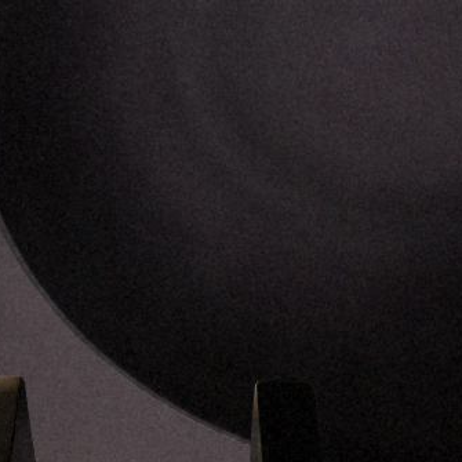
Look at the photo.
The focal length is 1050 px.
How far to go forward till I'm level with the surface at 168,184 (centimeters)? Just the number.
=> 13.2
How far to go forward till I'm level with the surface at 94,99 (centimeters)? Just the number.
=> 13.0
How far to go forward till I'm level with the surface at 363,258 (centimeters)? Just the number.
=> 12.6
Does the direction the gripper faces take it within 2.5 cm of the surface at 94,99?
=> No.
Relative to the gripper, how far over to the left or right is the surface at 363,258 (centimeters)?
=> 5.4 right
